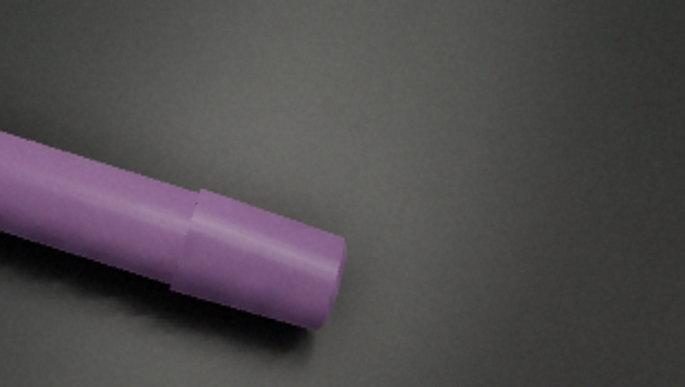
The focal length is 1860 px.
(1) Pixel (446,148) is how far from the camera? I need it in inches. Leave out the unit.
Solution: 13.0
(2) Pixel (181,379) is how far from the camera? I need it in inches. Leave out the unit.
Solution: 11.8
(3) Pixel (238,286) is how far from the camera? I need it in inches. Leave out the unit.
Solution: 11.7
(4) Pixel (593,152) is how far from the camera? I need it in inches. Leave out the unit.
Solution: 13.2
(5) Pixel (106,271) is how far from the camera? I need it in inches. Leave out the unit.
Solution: 12.0
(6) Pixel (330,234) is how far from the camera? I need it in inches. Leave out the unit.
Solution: 12.0
